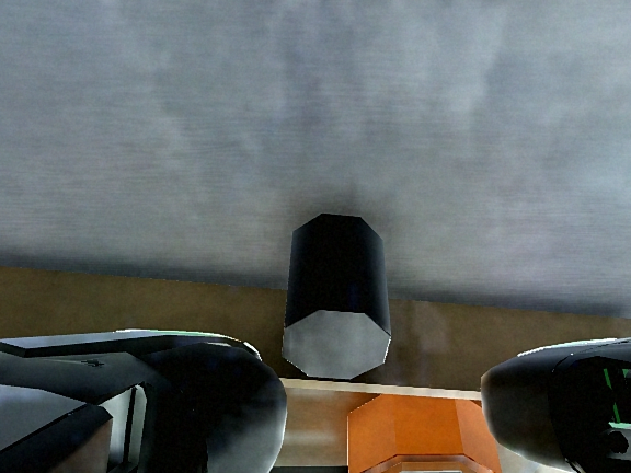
The point at (x=473, y=338) — depth? Round it. 6 in.
The point at (x=604, y=311) — depth? Round it. 6 in.
The point at (x=75, y=16) — depth? Round it. 4 in.
